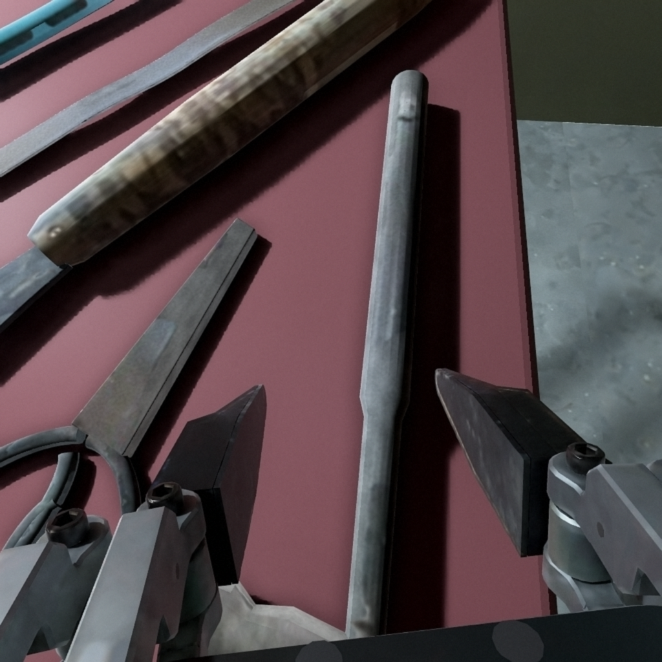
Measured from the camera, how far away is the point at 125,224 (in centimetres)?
25.8

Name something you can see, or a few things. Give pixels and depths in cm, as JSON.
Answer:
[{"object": "hammer", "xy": [240, 613], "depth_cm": 17.6}, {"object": "sickle", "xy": [317, 44], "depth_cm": 28.0}, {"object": "scissors", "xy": [188, 310], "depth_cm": 24.3}, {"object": "teal hacksaw", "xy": [78, 109], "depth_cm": 29.5}]

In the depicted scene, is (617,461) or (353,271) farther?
(617,461)

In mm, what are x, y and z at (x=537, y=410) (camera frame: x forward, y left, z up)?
(91, -42, -16)

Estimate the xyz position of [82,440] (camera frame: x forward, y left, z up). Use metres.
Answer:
(0.226, 0.124, -0.055)

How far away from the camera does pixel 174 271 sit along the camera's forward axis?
0.860 feet

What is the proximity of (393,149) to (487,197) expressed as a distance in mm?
64

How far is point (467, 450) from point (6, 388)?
0.244m

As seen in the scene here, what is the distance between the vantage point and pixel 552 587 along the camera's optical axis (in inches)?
2.95

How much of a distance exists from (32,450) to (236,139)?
202 millimetres

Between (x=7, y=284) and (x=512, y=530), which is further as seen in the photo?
(x=7, y=284)

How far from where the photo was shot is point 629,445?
2.059ft

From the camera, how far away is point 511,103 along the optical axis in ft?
0.979

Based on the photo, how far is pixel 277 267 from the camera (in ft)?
0.854

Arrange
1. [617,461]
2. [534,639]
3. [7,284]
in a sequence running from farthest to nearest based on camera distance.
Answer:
1. [617,461]
2. [7,284]
3. [534,639]

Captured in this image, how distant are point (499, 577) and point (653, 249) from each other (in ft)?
2.417

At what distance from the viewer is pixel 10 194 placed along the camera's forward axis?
0.942 ft

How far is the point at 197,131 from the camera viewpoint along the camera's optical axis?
25.9 centimetres
